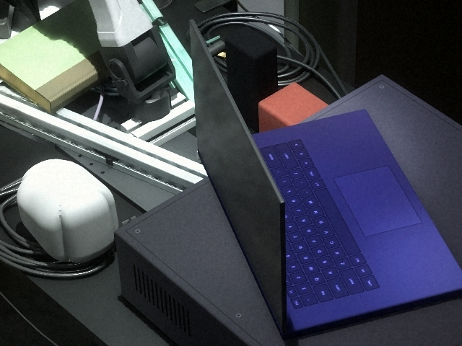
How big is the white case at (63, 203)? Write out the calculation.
Physical span ~ 15.8 cm
Edges: (32, 166), (104, 252)
Apparent span = sqrt((104 - 32)**2 + (252 - 166)**2) = 112 px
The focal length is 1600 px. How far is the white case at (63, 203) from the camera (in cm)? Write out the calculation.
Depth = focal length * physical span / apparent span = 1600 * 15.8 / 112 = 225.7 cm
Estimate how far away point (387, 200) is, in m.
2.033
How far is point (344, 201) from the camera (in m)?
2.034
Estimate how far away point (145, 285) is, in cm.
203.3
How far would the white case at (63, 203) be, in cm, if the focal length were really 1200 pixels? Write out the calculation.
Depth = focal length * physical span / apparent span = 1200 * 15.8 / 112 = 169.3 cm
